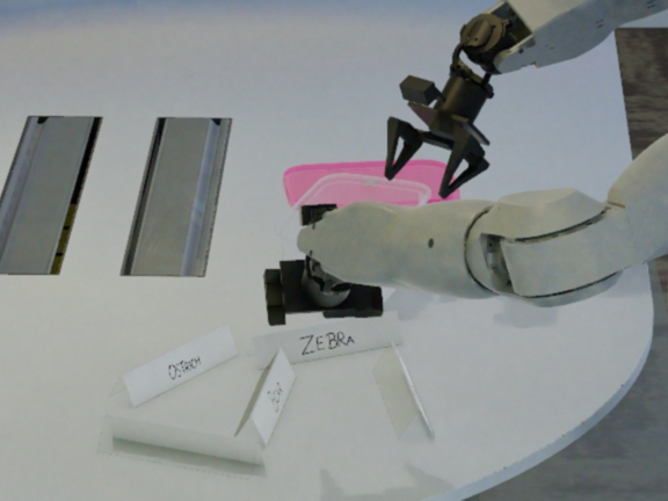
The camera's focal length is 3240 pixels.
does the spot at pixel (458, 120) sit further than 2 metres away from the lens Yes
Depth estimate for the spot at pixel (78, 37), please. (Unit: m) Digits only. 5.28
How far away does the spot at pixel (40, 120) sit from the point where this was shot? (Unit: m) Digits only. 4.95
Estimate how far from the lens the spot at pixel (57, 349) is. (Unit: m) Digits only. 4.16
Is the camera more than 2 metres away from the spot at pixel (17, 287)? Yes
What's the depth to the spot at pixel (312, 275)? (Unit: m) Digits only. 3.64
Tell me how far into the scene the spot at pixel (43, 489) sits, measured from the camera. (Unit: m) Digits only. 3.80
